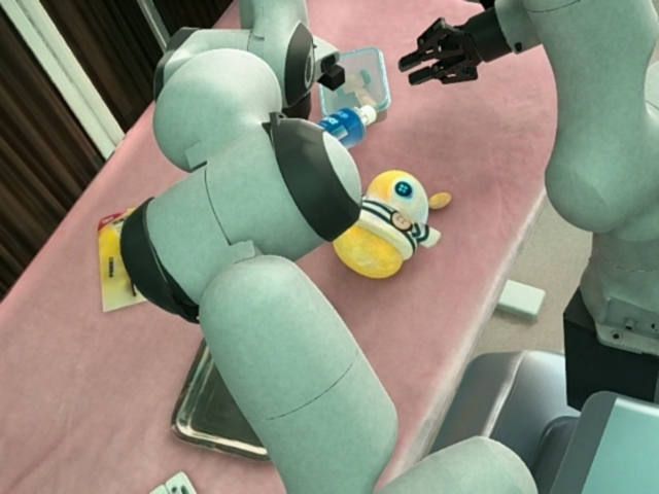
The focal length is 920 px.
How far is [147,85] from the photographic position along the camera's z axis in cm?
189.4

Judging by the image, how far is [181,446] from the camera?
1305mm

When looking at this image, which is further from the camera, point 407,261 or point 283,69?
point 407,261

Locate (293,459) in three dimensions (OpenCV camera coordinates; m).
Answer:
(-0.028, 0.169, 0.733)

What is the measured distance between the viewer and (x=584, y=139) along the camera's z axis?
930mm

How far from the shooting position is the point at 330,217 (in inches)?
29.48

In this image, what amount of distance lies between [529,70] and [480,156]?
190mm

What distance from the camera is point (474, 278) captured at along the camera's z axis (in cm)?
133.9

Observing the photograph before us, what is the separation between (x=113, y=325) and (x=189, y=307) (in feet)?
2.282

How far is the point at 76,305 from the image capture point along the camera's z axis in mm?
1482

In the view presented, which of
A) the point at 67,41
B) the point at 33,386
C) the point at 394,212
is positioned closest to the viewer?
the point at 394,212

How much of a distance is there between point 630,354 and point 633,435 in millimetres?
159

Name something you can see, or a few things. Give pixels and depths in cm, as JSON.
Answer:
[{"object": "yellow plush toy", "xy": [380, 231], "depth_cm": 131.3}]

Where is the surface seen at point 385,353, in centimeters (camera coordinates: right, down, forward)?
(8.0, 15.1, 131.1)

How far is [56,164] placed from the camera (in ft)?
5.448

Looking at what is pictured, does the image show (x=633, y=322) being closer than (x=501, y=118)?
Yes

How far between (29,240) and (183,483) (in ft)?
1.990

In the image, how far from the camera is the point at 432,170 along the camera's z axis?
1.463 meters
